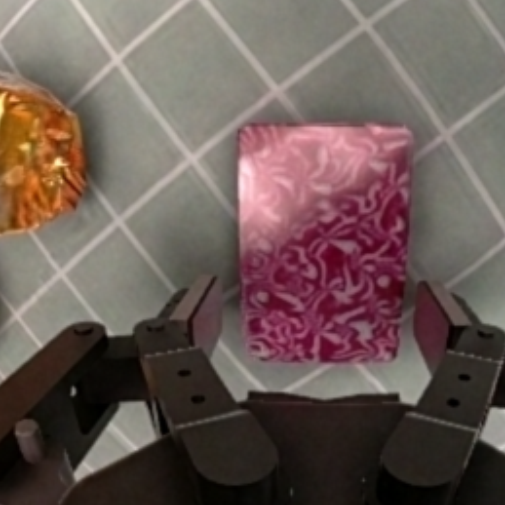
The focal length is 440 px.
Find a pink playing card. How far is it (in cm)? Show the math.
Position in the image: (332, 217)
Edges: (239, 245), (407, 245)
Size in the image = 407 − 239 = 168 px
Physical size ≈ 5.7 cm
Depth = focal length × physical size ÷ size in the image = 440 × 5.7 ÷ 168 = 14.9 cm
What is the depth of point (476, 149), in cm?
14.7
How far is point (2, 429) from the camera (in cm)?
6.0
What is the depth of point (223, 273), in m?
0.16
